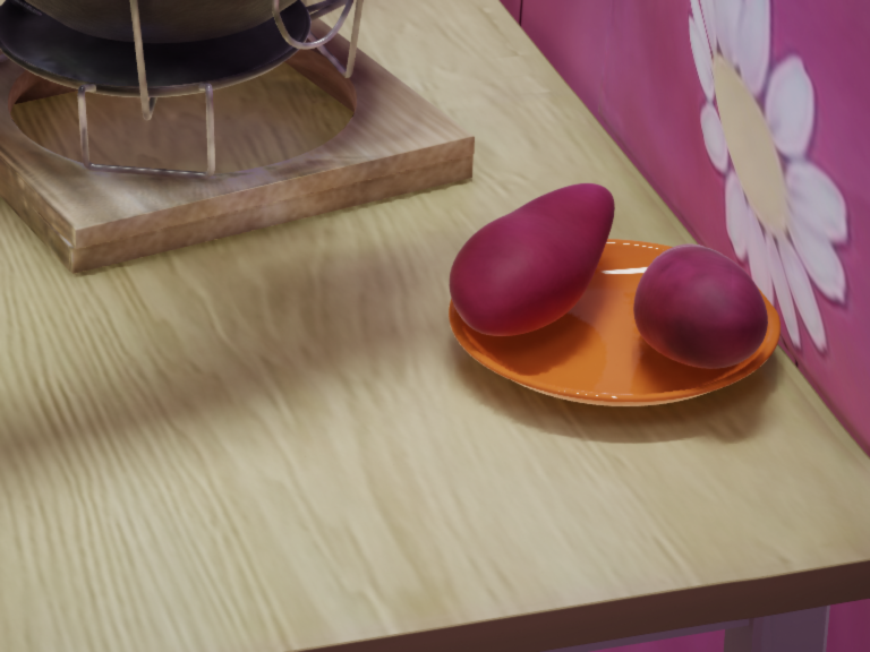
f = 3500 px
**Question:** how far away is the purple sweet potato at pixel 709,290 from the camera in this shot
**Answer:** 1.54 m

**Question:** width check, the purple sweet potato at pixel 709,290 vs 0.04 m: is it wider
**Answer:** yes

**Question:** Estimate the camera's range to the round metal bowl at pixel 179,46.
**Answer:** 1.77 m

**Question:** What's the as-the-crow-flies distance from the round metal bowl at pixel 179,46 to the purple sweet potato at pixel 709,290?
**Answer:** 0.36 m

